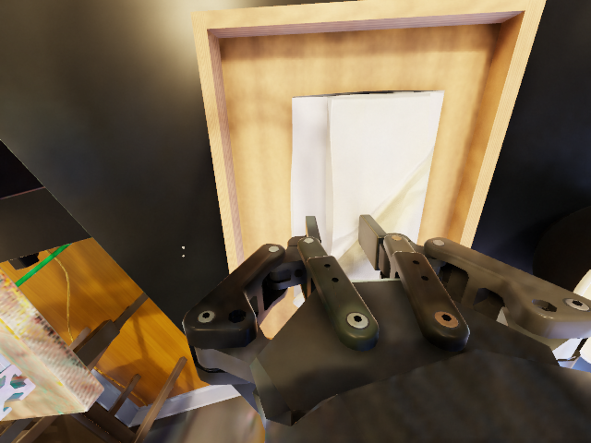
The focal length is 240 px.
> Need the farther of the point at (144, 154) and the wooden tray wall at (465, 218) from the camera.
The point at (144, 154)
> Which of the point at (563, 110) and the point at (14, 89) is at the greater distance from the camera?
The point at (14, 89)
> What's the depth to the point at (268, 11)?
Roughly 0.129 m
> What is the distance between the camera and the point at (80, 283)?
Roughly 1.275 m
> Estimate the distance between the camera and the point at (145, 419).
Roughly 1.132 m
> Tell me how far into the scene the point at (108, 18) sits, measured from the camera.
Roughly 0.159 m
